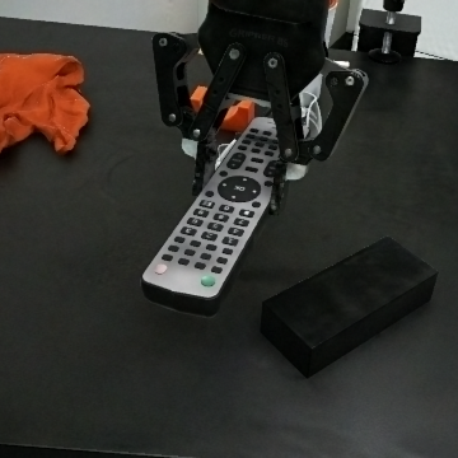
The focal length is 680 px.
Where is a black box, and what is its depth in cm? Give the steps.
Position in the image: (358, 290)
Edges: (327, 267), (371, 337)
Size in pixels = sqrt((371 - 327)^2 + (337 - 267)^2) = 83 px
Real size ≈ 5.9 cm
Depth = focal length * real size / size in pixels = 680 * 5.9 / 83 = 48.3 cm
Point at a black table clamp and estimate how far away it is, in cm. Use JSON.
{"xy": [391, 29], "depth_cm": 82.1}
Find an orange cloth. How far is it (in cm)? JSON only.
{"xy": [15, 82], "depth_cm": 68.1}
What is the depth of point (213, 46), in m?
0.43
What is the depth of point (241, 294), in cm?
51.0
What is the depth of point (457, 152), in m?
0.70
